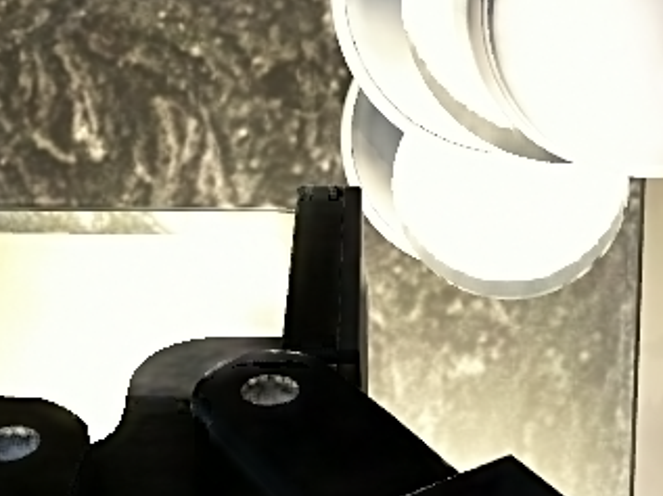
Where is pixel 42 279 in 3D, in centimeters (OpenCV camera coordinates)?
(-12.0, 1.3, 66.0)

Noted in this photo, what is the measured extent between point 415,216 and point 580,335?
0.429 ft

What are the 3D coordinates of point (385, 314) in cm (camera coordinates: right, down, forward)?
(1.8, 2.2, 51.1)

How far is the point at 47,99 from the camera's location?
1.640 ft

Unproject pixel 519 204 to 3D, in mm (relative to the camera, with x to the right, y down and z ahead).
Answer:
(48, -11, 400)

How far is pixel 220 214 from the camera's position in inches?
25.63

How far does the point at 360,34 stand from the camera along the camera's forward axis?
36.1cm

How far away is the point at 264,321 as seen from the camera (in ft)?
2.167

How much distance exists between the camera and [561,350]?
512mm

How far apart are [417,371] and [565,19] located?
31.1 cm

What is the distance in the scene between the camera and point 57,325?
26.15 inches

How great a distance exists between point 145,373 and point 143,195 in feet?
1.242

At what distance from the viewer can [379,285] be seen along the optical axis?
0.509m

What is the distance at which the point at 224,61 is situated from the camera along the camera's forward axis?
0.497 meters

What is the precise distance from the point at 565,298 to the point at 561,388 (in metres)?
0.030

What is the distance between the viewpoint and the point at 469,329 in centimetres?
51.1
